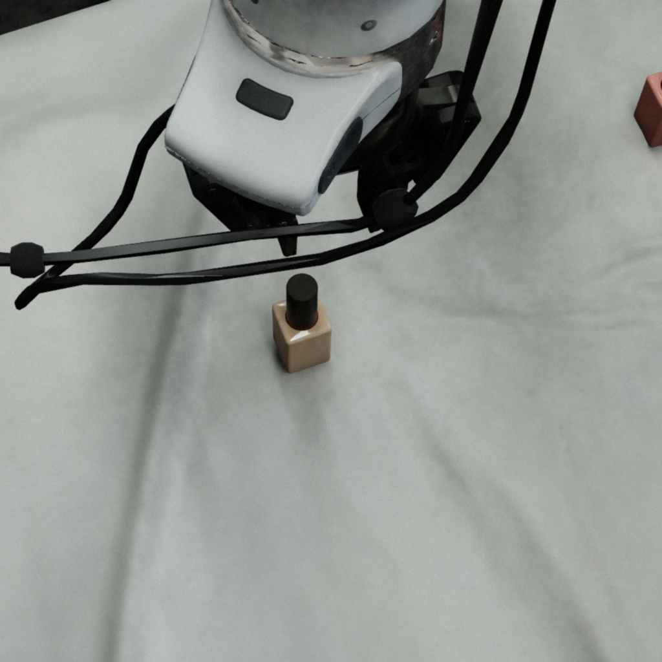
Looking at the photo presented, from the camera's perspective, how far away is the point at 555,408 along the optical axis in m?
0.885

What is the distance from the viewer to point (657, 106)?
0.927 meters

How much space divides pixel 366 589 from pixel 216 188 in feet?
0.841

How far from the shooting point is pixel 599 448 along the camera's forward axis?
2.885 feet

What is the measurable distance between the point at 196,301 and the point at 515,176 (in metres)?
0.212

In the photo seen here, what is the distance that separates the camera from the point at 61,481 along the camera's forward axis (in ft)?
2.821

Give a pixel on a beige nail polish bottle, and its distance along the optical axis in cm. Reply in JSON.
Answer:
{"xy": [302, 341], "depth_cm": 85.4}

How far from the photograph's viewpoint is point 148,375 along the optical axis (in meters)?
0.885

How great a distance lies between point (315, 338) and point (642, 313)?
20.0cm

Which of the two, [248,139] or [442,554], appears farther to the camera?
[442,554]

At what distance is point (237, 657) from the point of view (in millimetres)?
821

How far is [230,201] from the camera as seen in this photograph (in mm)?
715

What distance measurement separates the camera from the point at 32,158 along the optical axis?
0.948m

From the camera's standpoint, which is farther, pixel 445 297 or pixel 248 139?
pixel 445 297

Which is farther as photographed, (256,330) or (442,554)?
(256,330)

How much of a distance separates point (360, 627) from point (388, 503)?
0.233 feet

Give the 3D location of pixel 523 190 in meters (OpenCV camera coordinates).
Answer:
(0.117, -0.086, 0.945)

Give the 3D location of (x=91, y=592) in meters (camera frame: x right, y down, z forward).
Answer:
(-0.129, 0.141, 0.835)
